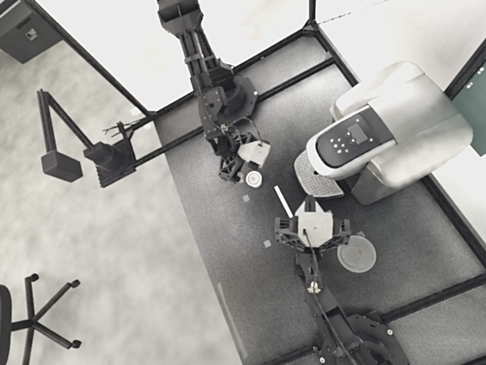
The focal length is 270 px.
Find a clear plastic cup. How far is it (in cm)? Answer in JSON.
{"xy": [348, 255], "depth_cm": 82.0}
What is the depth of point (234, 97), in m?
0.944
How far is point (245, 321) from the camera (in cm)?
84.4
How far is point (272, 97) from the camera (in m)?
1.037
